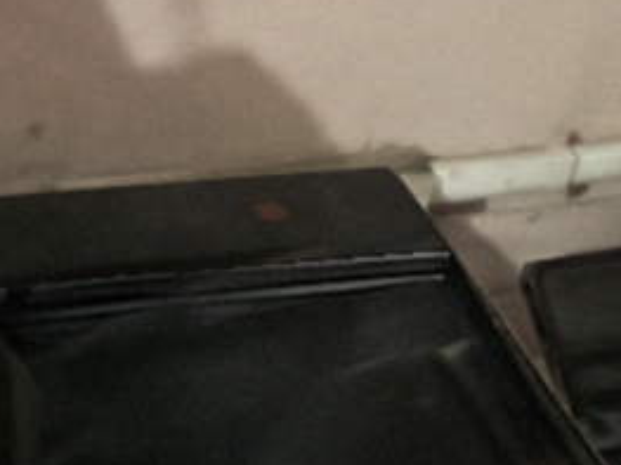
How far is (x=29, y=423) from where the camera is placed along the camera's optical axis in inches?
10.07

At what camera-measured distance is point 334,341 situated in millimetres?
273

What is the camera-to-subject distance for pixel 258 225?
28.8 cm

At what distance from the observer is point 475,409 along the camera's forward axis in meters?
0.241

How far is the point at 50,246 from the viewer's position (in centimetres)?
26.9

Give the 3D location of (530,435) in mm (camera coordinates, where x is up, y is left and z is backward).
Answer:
(-62, -65, -228)

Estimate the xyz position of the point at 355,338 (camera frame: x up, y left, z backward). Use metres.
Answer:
(-0.039, -0.015, -0.273)

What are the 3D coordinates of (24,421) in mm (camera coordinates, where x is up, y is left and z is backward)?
(-67, 102, -252)

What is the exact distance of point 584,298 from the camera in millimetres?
485

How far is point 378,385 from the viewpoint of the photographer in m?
0.254

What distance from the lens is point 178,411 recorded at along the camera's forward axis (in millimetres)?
255

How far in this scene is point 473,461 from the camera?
226mm
